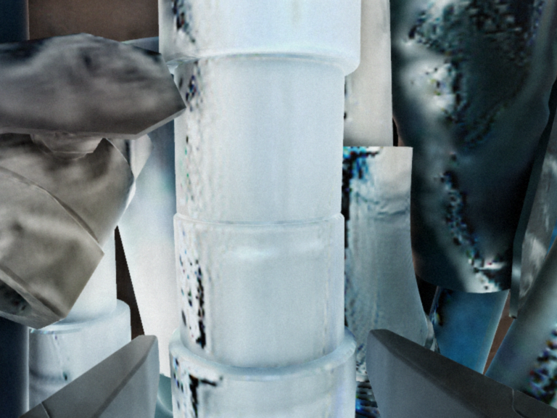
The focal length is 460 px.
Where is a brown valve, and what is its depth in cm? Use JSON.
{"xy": [46, 226], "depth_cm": 7.3}
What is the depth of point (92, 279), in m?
0.119
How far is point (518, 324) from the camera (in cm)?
12.1
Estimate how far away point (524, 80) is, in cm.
10.2
